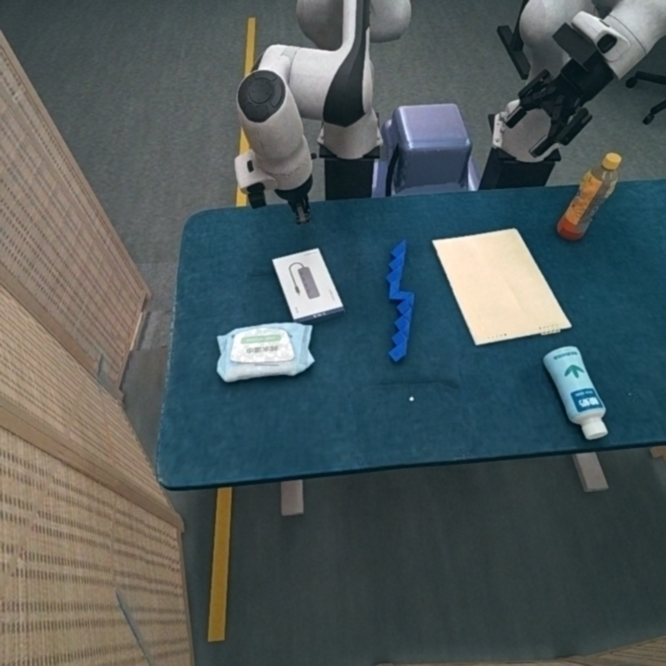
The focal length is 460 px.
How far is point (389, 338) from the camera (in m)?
0.978
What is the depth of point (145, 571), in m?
1.071
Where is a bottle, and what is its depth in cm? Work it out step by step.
Position in the image: (584, 401)
Opposite edges: (557, 349), (591, 422)
Apparent size = sqrt((591 - 557)^2 + (422 - 349)^2) = 81 px
True size ≈ 14.6 cm
Distance = focal length * true size / apparent size = 460 * 14.6 / 81 = 82.9 cm
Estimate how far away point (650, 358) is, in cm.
94.7
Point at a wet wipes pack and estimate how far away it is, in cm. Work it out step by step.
Position in the image: (287, 358)
Opposite edges: (220, 355), (307, 346)
Apparent size = sqrt((307 - 220)^2 + (355 - 346)^2) = 87 px
True size ≈ 17.5 cm
Distance = focal length * true size / apparent size = 460 * 17.5 / 87 = 92.5 cm
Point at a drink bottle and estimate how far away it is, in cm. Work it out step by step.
Position in the image: (586, 204)
Opposite edges: (568, 239), (606, 168)
Apparent size = sqrt((606 - 568)^2 + (239 - 168)^2) = 81 px
True size ≈ 18.5 cm
Distance = focal length * true size / apparent size = 460 * 18.5 / 81 = 105.1 cm
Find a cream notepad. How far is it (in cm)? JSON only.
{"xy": [508, 286], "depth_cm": 104.0}
